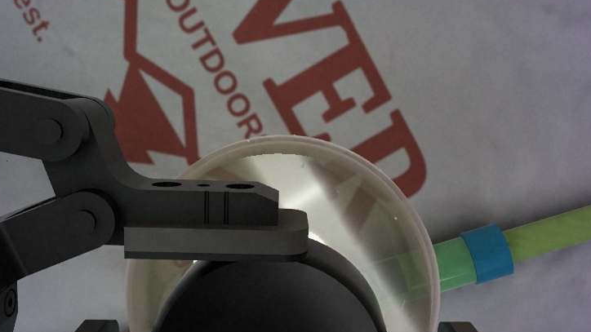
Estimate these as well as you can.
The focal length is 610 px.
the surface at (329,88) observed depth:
31.2 centimeters.
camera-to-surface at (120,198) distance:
12.7 centimeters.
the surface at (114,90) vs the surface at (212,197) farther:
The surface at (114,90).
